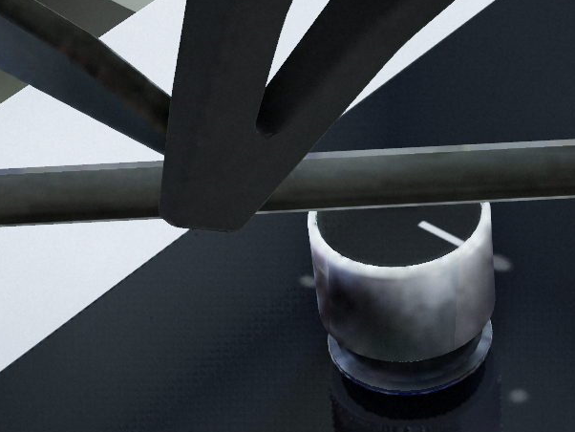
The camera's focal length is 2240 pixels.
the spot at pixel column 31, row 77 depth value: 12.1 in
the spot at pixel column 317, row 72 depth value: 11.3 in
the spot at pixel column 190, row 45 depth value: 10.7 in
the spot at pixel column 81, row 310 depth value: 19.2 in
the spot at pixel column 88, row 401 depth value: 18.3 in
